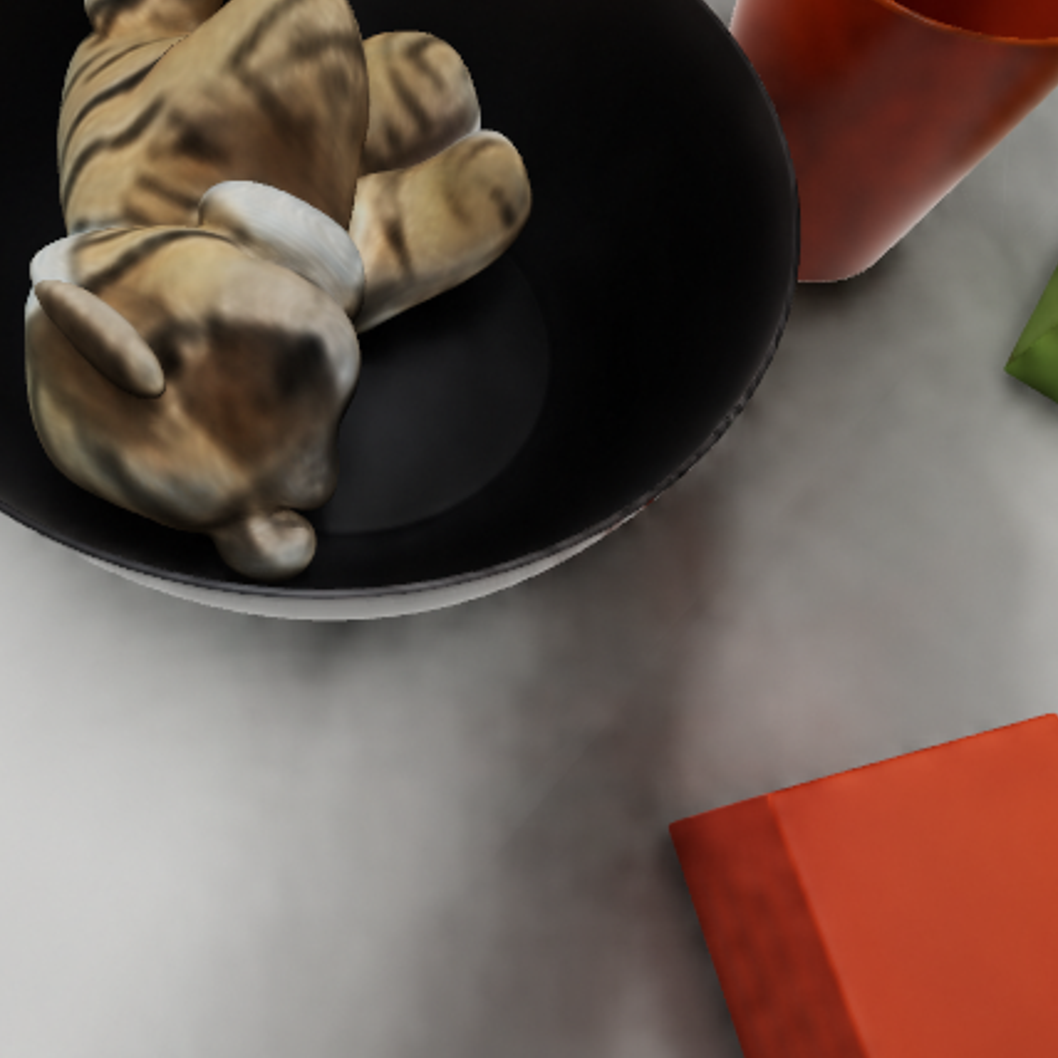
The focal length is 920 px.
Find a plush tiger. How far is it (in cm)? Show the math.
Position in the image: (167, 328)
Opposite edges: (55, 465), (349, 7)
Apparent span = √((349 − 55)² + (465 − 7)²) = 544 px
Physical span ≈ 9.2 cm
Distance from the camera = focal length × physical span ÷ apparent span = 920 × 9.2 ÷ 544 = 15.6 cm
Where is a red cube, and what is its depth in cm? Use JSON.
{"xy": [957, 1022], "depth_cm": 13.1}
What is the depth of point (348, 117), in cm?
16.6
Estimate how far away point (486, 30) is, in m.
0.220
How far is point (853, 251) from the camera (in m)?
0.230
